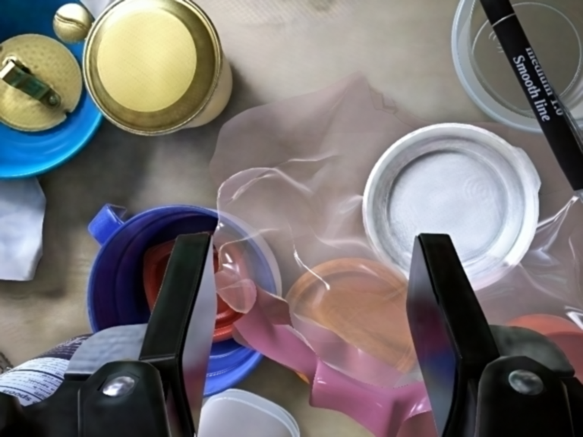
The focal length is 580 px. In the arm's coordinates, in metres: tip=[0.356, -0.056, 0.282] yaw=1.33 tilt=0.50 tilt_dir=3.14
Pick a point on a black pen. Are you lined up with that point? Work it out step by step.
Black pen: at (516, 51)
Where the gripper would land: (343, 213)
Error right in the picture ≈ 0.077 m
Error up in the picture ≈ 0.076 m
Picture right, in the arm's axes = (cos(yaw), sin(yaw)) = (cos(1.33), sin(1.33)) = (0.238, 0.971)
Picture up, in the arm's axes = (-sin(yaw), cos(yaw)) = (-0.971, 0.238)
Move = error right · picture right + error up · picture up = 0.077 · (0.238, 0.971) + 0.076 · (-0.971, 0.238) = (-0.055, 0.093) m
Goal = tip + move = (0.356, -0.056) + (-0.055, 0.093) = (0.301, 0.037) m
Length of the move = √((-0.055)² + 0.093²) = 0.108 m
Lined up (within 0.02 m)? 0.108 ≥ 0.02, so no
